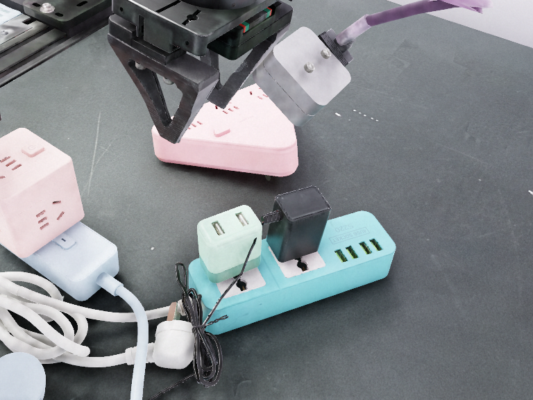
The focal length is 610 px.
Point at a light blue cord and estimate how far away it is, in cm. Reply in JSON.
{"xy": [134, 303], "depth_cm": 43.0}
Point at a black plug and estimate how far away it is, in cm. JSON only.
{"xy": [304, 211], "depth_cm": 42.9}
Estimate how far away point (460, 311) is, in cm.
47.7
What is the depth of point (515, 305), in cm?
48.5
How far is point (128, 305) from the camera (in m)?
0.46
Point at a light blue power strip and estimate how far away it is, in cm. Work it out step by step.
Position in the image: (78, 263)
Edge pixels: (59, 287), (98, 234)
Span in pixels = √((98 - 59)² + (287 - 234)²) = 66 px
Real span ≈ 4.8 cm
Distance = focal length · real span / span in pixels = 610 · 4.8 / 66 = 44.4 cm
